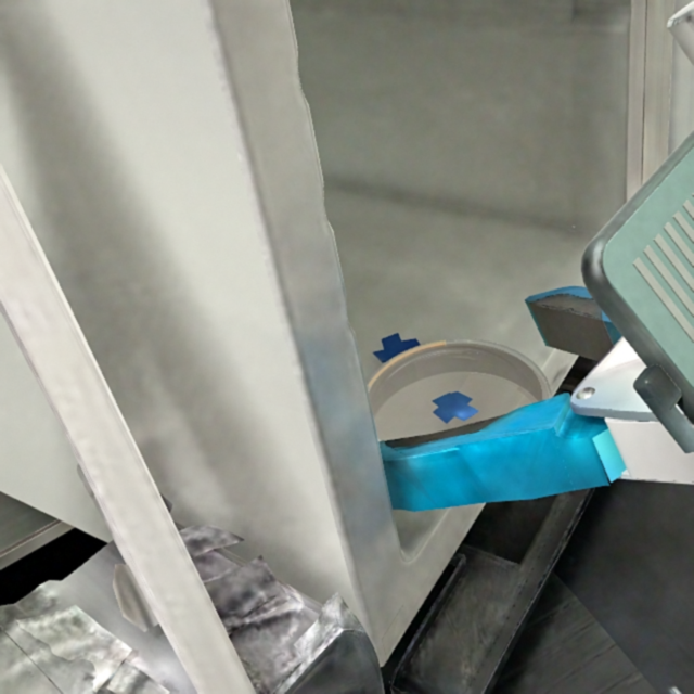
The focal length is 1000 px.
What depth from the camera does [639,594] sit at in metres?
0.492

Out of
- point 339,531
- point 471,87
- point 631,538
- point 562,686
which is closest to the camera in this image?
point 339,531

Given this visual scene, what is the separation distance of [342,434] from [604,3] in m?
0.296

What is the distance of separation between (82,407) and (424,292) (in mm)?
324

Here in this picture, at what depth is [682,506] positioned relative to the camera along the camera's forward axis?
0.528 m

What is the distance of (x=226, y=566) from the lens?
409 mm

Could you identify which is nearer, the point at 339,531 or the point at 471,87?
the point at 339,531

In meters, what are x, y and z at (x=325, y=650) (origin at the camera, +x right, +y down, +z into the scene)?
(-0.008, 0.112, 0.370)

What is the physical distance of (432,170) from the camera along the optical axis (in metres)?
0.646

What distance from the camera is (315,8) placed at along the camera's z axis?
0.617m

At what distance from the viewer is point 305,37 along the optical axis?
0.636 meters

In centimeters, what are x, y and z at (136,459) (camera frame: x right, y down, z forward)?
(-6.3, 3.4, 30.1)

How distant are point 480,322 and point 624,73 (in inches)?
6.02

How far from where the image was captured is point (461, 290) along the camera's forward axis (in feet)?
1.907

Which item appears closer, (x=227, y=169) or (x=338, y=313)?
(x=227, y=169)

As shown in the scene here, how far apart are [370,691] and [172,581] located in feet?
0.385

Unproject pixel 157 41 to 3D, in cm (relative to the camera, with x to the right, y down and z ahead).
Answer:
(-5.1, -8.2, 26.9)

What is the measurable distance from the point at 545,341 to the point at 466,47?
0.192 m

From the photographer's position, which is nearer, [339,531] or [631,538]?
[339,531]

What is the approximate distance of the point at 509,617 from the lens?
466 millimetres

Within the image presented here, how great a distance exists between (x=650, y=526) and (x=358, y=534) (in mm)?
205

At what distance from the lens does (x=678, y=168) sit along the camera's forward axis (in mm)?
267

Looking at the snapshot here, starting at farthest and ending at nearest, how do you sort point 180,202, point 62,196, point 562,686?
point 562,686 → point 62,196 → point 180,202
